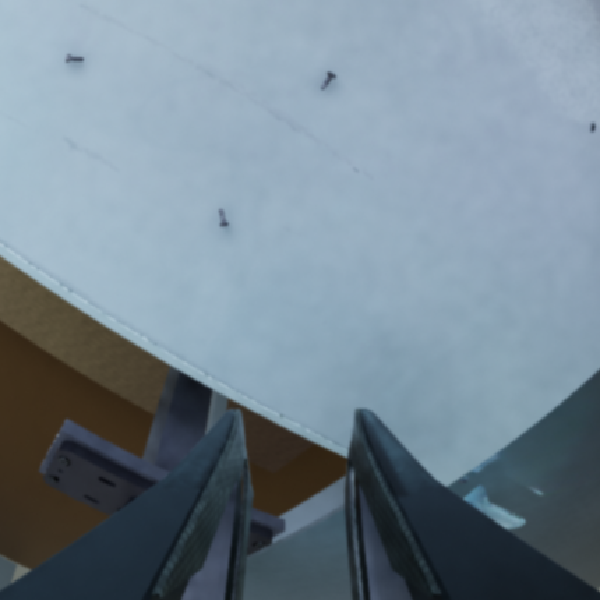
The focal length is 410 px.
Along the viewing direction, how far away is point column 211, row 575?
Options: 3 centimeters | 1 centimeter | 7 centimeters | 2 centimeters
7 centimeters

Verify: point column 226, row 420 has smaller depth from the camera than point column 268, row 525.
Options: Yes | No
Yes

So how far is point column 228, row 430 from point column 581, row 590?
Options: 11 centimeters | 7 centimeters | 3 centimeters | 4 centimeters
7 centimeters

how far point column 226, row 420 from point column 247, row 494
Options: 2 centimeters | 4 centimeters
2 centimeters

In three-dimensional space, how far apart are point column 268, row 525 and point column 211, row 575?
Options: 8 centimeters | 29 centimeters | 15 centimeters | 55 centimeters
29 centimeters

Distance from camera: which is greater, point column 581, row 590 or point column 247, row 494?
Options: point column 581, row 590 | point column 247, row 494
point column 247, row 494

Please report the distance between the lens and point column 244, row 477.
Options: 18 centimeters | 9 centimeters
9 centimeters

